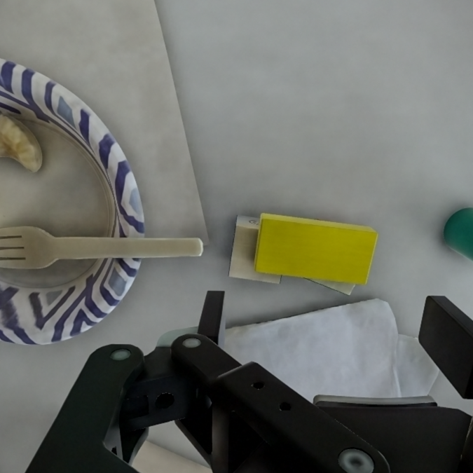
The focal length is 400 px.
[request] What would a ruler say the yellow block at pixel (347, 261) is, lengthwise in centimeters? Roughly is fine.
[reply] Physically, the yellow block at pixel (347, 261) is about 6 centimeters in length.
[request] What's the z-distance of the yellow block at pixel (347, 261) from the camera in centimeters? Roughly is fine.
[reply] Looking through the camera, the yellow block at pixel (347, 261) is about 21 centimeters away.
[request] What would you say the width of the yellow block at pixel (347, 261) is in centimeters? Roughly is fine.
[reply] The estimated width of the yellow block at pixel (347, 261) is 3 centimeters.
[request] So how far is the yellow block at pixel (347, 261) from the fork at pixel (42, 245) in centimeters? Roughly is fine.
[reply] The direct distance between the yellow block at pixel (347, 261) and the fork at pixel (42, 245) works out to 17 centimeters.
